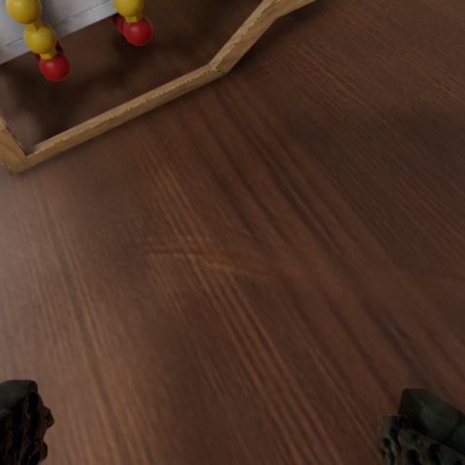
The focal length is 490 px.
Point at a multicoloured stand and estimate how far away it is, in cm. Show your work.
Pixel: (21, 11)
Edges: (26, 43), (54, 30)
Size in the image = √((54 − 26)² + (43 − 30)²) = 31 px
Physical size ≈ 1.3 cm
Depth = focal length × physical size ÷ size in the image = 490 × 1.3 ÷ 31 = 20.5 cm
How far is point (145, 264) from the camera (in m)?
0.18
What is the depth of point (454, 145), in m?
0.19
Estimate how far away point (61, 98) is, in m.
0.25
